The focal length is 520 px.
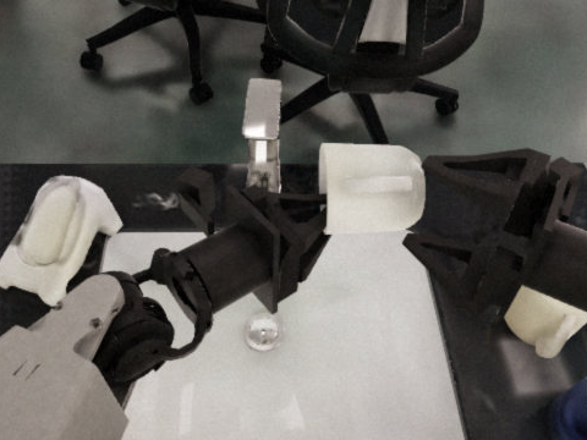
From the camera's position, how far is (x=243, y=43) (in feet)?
6.023

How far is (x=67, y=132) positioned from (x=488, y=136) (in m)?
1.276

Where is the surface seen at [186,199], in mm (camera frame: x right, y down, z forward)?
(-95, -18, 461)

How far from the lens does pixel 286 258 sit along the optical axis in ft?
1.376

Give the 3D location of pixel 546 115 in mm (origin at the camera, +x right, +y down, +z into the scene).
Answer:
(825, -341, 1684)

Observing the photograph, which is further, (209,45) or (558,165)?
(209,45)

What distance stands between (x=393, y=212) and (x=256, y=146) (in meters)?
0.270

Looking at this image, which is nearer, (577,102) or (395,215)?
(395,215)

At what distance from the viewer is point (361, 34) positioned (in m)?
1.094

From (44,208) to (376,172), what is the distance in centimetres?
41.4

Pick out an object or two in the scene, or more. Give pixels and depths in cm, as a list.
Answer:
- office chair [202, 89]: 159.3 cm
- chrome tap lever [263, 126]: 57.4 cm
- white bathroom holder [75, 251]: 61.9 cm

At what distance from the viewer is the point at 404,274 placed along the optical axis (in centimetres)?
75.5

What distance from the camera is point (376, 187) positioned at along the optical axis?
0.381 meters

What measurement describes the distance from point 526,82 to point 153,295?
1.550 metres

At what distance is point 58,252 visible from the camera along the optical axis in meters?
0.618

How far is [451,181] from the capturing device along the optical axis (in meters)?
0.381

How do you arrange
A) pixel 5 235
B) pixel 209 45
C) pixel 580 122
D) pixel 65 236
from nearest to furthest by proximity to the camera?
pixel 65 236
pixel 5 235
pixel 580 122
pixel 209 45

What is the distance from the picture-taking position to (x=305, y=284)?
813 mm
